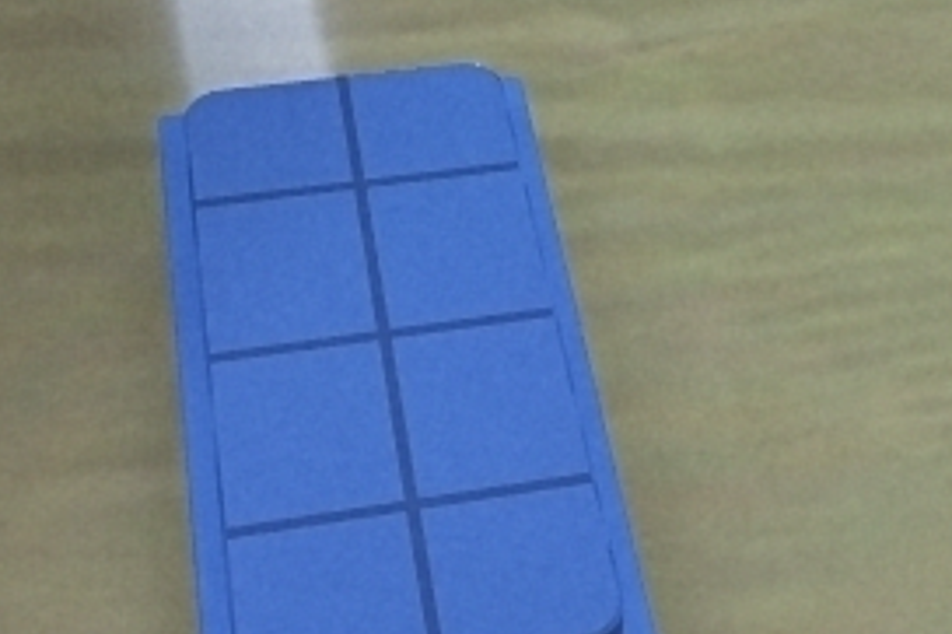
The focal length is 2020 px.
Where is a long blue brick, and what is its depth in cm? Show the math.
Position in the image: (491, 541)
Edges: (189, 500), (604, 421)
Apparent span = √((604 - 189)² + (500 - 421)²) = 422 px
True span ≈ 3.1 cm
Depth = focal length · true span / apparent span = 2020 · 3.1 / 422 = 14.8 cm
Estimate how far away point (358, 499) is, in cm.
14.4
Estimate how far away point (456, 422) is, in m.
0.149
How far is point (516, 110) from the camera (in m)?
0.177
